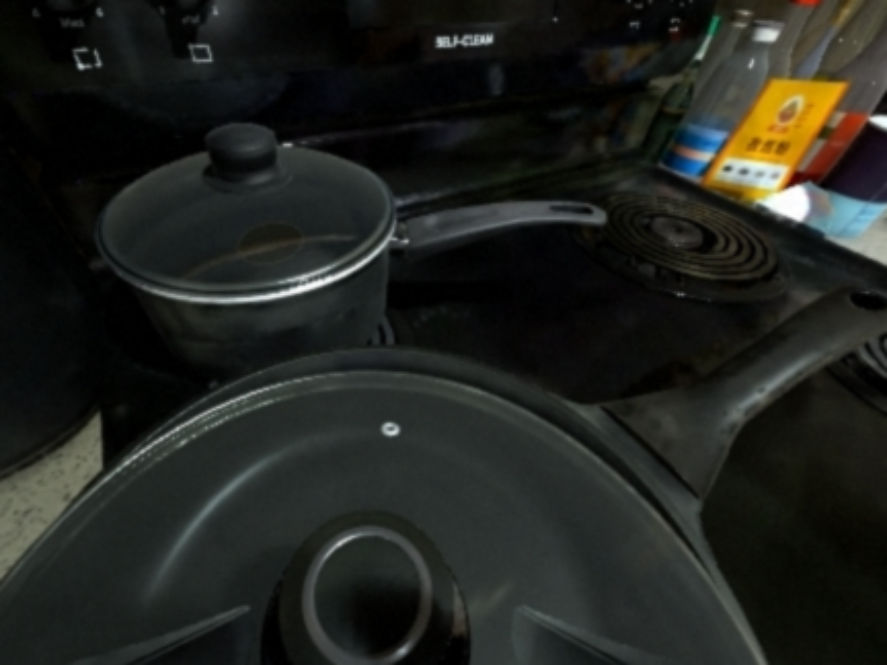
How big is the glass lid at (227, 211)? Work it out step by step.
Physical size ≈ 19.0 cm
Edge pixels: (103, 211), (395, 211)
Apparent size = 395 - 103 = 292 px
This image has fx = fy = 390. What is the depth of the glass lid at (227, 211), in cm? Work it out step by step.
Depth = focal length × physical size / apparent size = 390 × 19.0 / 292 = 25.4 cm
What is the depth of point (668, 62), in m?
0.512
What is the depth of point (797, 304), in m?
0.392
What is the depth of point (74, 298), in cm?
31.6
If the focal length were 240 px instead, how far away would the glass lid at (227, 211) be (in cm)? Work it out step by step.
Depth = focal length × physical size / apparent size = 240 × 19.0 / 292 = 15.6 cm
